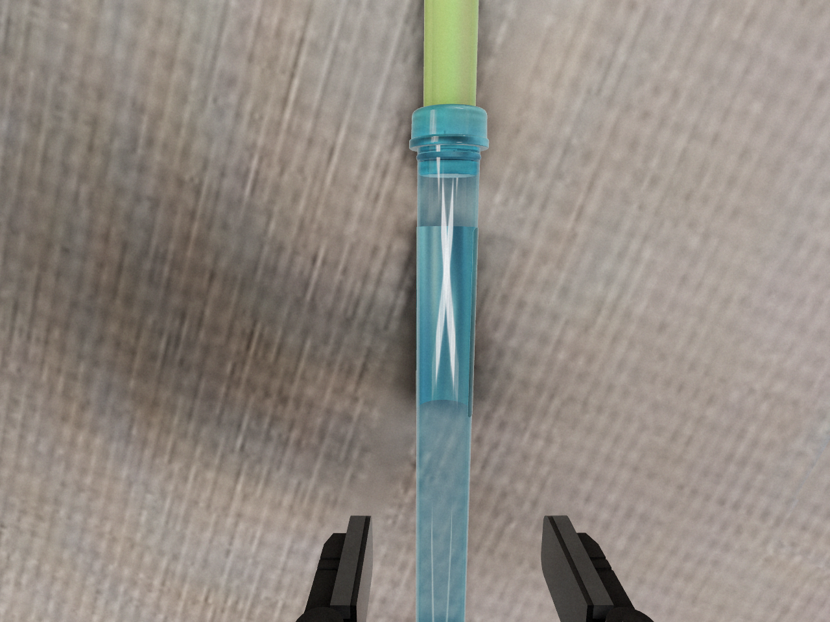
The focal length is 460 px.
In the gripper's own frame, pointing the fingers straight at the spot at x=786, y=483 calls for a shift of 171 millimetres to the right and 27 millimetres down.
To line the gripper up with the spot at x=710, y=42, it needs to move 106 millimetres to the right.
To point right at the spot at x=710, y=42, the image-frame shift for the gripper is up.
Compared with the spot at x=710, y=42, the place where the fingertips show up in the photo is lower.
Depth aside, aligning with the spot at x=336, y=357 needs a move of 51 millimetres to the left and 39 millimetres up.
